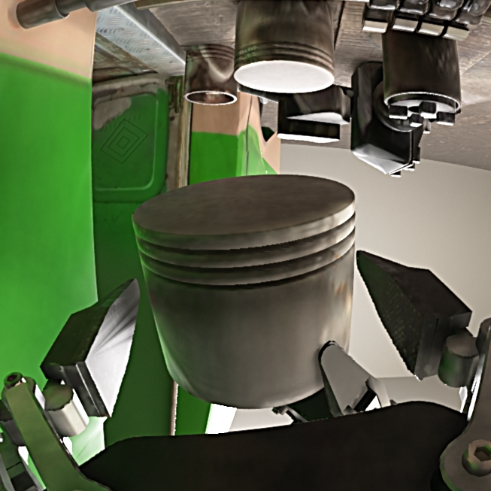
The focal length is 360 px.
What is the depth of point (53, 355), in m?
0.085
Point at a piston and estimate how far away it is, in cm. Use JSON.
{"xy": [242, 239], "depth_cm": 8.8}
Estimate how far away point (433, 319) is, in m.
0.078
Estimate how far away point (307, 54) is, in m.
0.212
